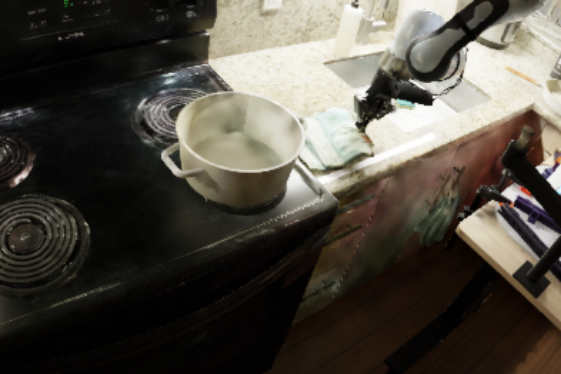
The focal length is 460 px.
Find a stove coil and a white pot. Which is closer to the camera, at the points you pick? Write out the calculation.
Stove coil: at (26, 243), depth ≈ 68.6 cm
White pot: at (259, 146), depth ≈ 100.1 cm
Compare the depths: 68.6 < 100.1
Closer to the camera: stove coil
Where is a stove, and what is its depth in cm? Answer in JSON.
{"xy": [122, 207], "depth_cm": 81.5}
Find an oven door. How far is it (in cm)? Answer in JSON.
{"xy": [167, 354], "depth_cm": 91.0}
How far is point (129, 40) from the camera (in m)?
1.03
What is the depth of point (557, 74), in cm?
186.3
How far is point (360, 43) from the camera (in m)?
1.65
